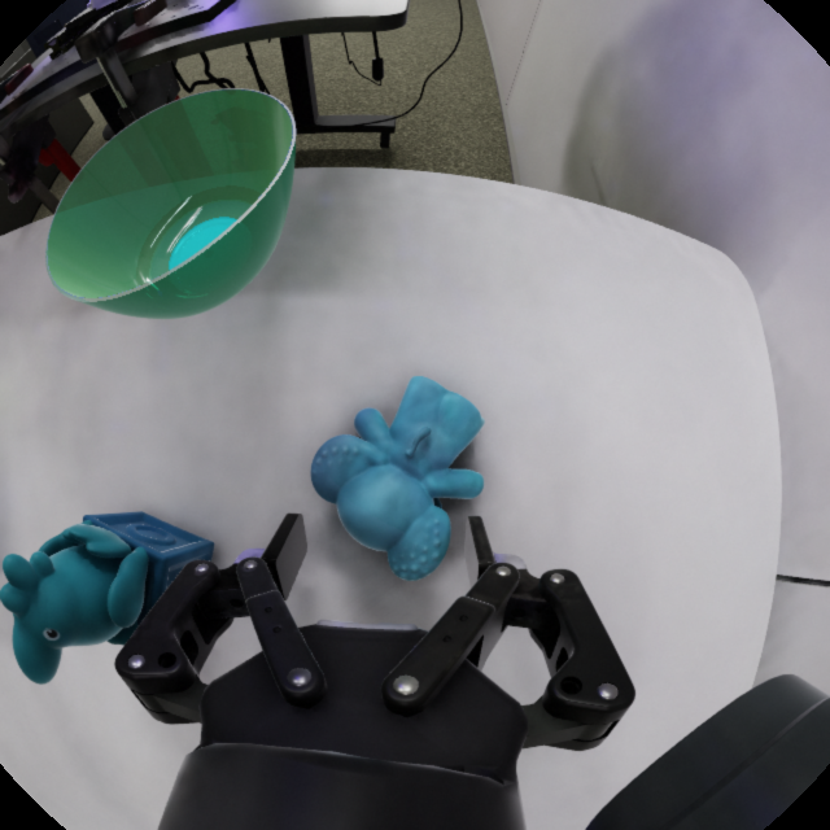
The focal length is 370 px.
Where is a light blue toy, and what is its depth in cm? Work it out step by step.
Location: (372, 499)
Opposite edges: (350, 535), (477, 408)
Size in pixels = sqrt((477 - 350)^2 + (535 - 408)^2) = 180 px
True size: about 8.2 cm
Distance from the camera = focal length * true size / size in pixels = 370 * 8.2 / 180 = 16.9 cm
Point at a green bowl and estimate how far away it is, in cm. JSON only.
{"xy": [222, 169], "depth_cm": 19.2}
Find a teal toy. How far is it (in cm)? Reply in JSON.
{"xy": [74, 568], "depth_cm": 9.0}
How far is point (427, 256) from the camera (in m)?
0.218
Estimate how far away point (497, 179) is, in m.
1.005
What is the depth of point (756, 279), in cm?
24.6
